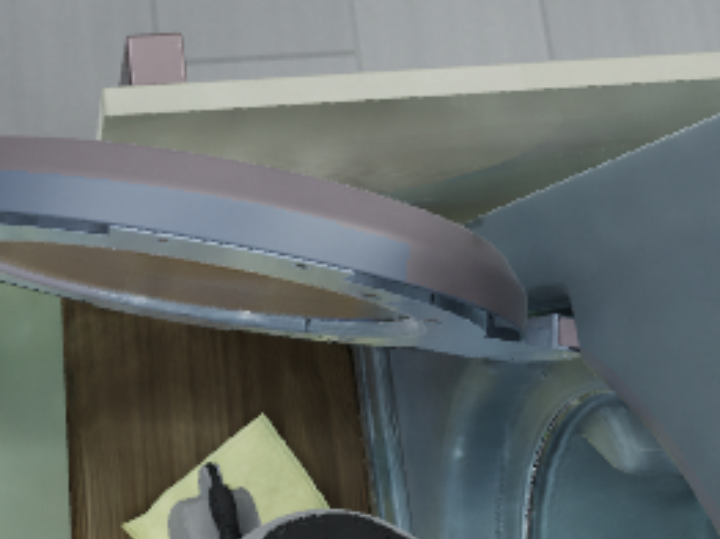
(1) Find the distance between the washing machine door at pixel (306,262) and the camera.
Solution: 11.4 inches
(2) depth of the point at (540,229)
Solution: 15.9 inches
(3) distance camera the point at (669,215)
Solution: 12.8 inches
(4) Tell me the distance from the viewpoint to the point at (526,457).
Solution: 20.3 inches
(5) Of the two, the point at (298,229) and the point at (336,1), which is closest to the camera?
Solution: the point at (298,229)
(6) Distance of the point at (671,281) from camera < 6 inches? Return a boolean.
Solution: false
(7) What is the distance between the camera and the point at (710,257)?
Solution: 12.1 inches
(8) I need the actual distance from the point at (671,281) to the washing machine door at pixel (306,262), not the on-screen one.
Solution: 4.4 inches
